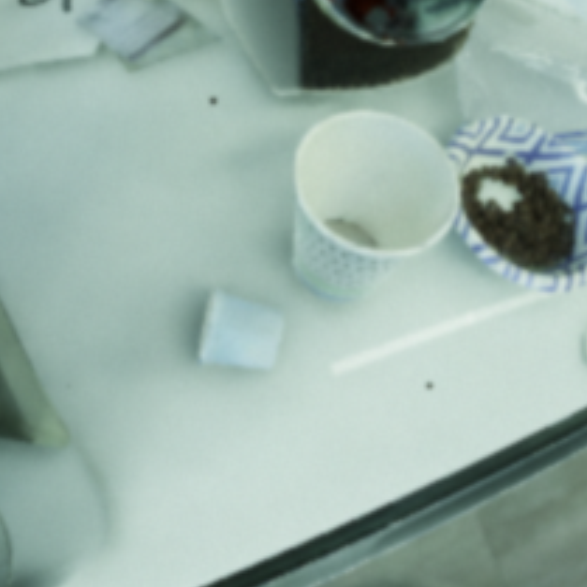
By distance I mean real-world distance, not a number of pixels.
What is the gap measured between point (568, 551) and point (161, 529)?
1250 mm

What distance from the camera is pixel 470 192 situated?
414 millimetres

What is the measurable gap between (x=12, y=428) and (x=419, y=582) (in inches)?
45.00

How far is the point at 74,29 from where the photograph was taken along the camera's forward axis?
42.9 cm

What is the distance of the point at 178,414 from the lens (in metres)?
0.338

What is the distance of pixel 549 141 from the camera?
408 millimetres

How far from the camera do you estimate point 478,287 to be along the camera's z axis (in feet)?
1.284

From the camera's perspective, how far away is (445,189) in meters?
0.291

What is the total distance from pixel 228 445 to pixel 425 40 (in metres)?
0.289

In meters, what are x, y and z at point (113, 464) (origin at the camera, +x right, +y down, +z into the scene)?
(-0.116, 0.103, 0.323)

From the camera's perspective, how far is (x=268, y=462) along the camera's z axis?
0.333 meters

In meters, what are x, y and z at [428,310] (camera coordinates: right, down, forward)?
(0.095, 0.010, 0.380)

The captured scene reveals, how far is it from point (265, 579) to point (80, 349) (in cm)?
21.4

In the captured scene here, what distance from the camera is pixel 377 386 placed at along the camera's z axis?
1.173 feet
